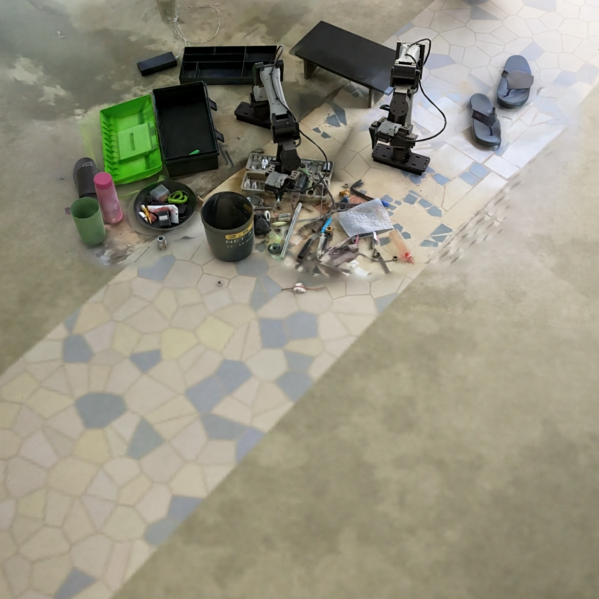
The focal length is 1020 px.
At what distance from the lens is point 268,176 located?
10.742ft

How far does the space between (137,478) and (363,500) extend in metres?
0.64

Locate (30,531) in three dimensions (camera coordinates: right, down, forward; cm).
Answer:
(-73.5, 63.5, 279.5)

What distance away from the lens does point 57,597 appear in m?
2.68

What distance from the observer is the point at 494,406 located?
9.872ft

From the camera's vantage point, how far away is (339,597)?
8.728ft

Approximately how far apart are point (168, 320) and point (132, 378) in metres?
0.23

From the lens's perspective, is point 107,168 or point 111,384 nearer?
point 111,384

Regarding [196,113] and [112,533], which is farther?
[196,113]

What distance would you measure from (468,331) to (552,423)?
0.39 m

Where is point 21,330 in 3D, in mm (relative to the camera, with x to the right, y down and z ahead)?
(-875, 98, 3218)

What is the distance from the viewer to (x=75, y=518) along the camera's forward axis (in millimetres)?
2815

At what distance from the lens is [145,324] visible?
3.22 meters

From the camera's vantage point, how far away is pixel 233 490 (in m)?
2.85

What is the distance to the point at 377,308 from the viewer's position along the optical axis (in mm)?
3236

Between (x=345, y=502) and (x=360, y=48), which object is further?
(x=360, y=48)

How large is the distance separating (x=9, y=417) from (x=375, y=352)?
1.11 metres
